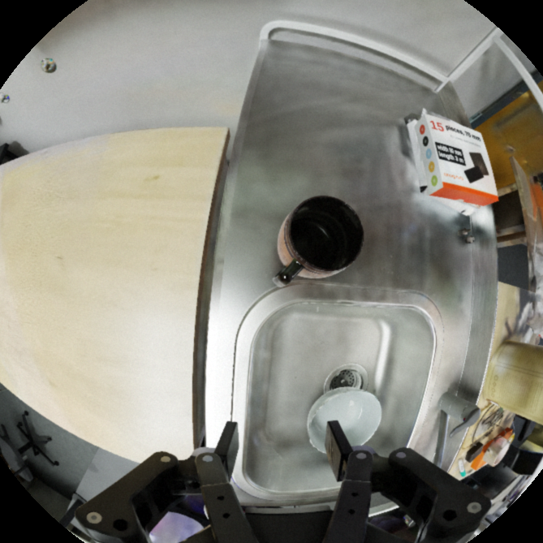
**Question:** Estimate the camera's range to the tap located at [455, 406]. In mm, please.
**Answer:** 288

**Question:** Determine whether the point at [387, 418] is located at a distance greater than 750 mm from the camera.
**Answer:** no

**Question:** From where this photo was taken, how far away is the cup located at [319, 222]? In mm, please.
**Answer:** 330

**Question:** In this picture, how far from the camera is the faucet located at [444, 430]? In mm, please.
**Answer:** 287

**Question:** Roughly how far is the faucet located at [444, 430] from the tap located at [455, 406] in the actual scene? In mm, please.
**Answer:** 59

